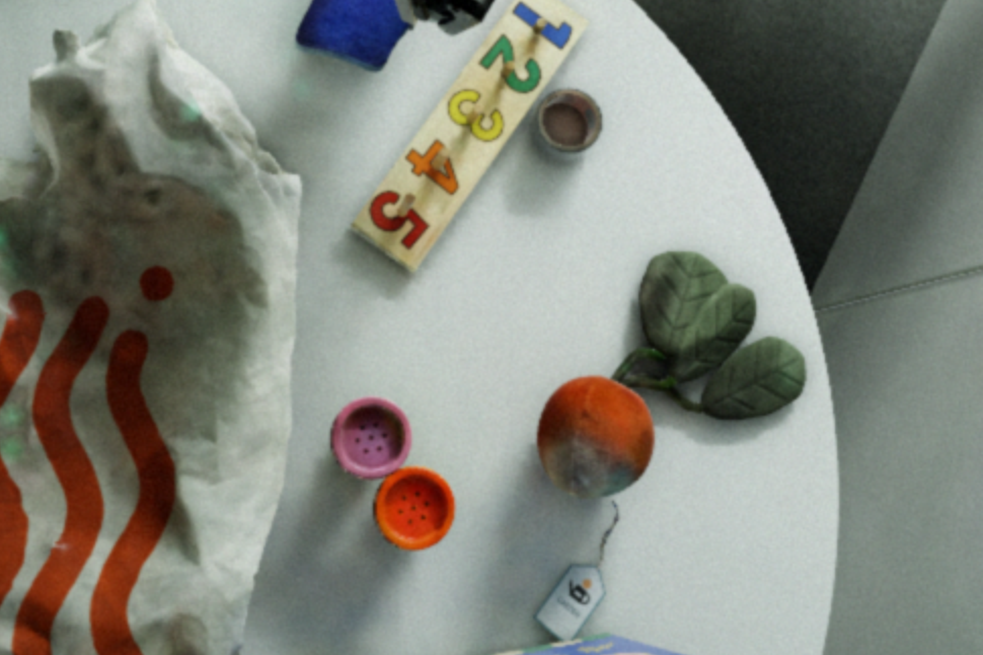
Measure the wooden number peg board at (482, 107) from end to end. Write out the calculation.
Actual span ≈ 21.8 cm
Edge pixels: (381, 250), (559, 1)
Span in pixels = √((559 - 381)² + (250 - 1)²) = 306 px
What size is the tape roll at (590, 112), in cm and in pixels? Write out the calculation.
Actual span ≈ 5.1 cm
Edge pixels: (539, 150), (591, 98)
Span in pixels = √((591 - 539)² + (150 - 98)²) = 74 px
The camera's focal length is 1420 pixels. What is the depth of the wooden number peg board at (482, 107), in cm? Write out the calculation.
Distance = focal length × actual span / span in pixels = 1420 × 21.8 / 306 = 101.2 cm
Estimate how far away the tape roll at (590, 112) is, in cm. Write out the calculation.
Distance = focal length × actual span / span in pixels = 1420 × 5.1 / 74 = 97.9 cm
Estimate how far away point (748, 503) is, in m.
0.969
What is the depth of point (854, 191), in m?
2.178
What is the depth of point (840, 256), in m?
2.092
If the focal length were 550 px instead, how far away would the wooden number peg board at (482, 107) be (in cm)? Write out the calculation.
Distance = focal length × actual span / span in pixels = 550 × 21.8 / 306 = 39.2 cm
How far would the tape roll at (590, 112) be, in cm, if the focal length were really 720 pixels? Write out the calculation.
Distance = focal length × actual span / span in pixels = 720 × 5.1 / 74 = 49.6 cm
